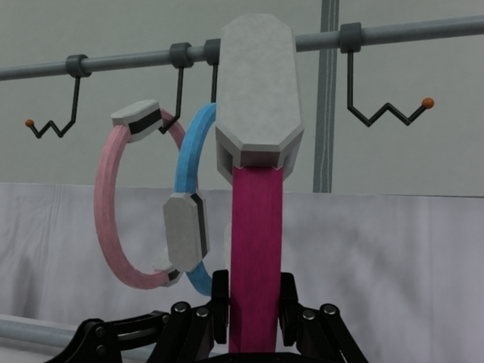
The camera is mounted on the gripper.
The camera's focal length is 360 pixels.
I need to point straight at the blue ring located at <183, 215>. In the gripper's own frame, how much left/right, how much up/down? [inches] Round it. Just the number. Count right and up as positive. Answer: -3, -3
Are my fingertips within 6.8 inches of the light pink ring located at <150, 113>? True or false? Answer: false
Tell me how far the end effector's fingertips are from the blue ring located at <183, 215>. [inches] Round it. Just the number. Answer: 9
